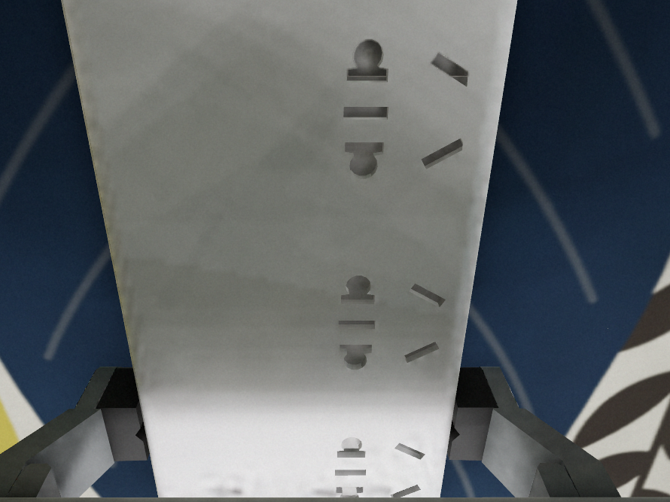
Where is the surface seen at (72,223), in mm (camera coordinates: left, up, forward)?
(73, 7, 147)

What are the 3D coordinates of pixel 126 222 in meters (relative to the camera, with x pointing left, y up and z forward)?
(0.040, 0.006, 0.103)

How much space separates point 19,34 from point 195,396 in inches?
3.69

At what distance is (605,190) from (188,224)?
0.110 meters

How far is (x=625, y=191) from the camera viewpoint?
148 mm

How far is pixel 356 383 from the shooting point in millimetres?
122

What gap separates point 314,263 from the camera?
0.108m

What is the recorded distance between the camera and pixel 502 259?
0.157 m

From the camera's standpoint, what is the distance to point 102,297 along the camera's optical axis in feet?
0.519

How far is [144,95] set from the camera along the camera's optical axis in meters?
0.093

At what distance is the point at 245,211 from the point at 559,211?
0.092 m

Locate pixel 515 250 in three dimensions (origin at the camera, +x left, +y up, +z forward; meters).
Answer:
(-0.051, 0.000, 0.155)

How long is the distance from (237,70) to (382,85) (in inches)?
0.97

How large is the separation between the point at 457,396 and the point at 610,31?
0.093 meters

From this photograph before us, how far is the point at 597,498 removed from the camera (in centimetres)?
9.7

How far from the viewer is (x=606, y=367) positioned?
6.97 inches

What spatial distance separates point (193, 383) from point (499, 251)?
0.299ft

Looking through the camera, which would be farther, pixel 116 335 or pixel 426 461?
pixel 116 335

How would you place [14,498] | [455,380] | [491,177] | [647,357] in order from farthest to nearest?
[647,357] > [491,177] > [455,380] > [14,498]

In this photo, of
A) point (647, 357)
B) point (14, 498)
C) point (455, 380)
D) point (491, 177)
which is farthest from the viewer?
point (647, 357)

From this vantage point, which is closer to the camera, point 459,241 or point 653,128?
point 459,241

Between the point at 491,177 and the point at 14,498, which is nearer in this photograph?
the point at 14,498

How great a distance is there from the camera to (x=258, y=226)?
10.4 cm
